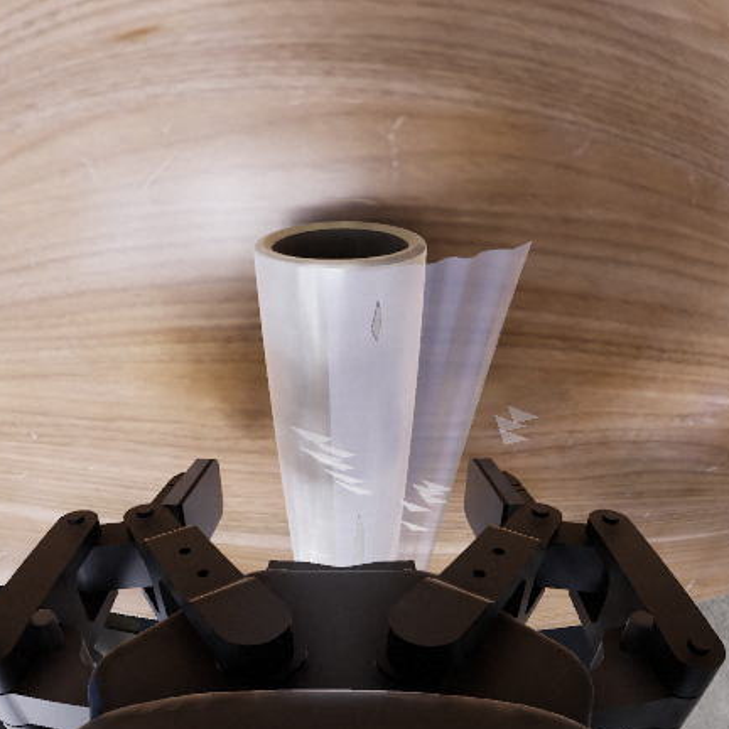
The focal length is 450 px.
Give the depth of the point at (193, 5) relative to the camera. 9.5cm.
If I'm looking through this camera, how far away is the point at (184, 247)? 13.4cm.
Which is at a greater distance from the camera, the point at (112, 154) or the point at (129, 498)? The point at (129, 498).
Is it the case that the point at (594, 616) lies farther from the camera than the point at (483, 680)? Yes.
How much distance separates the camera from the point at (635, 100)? 11.1cm.
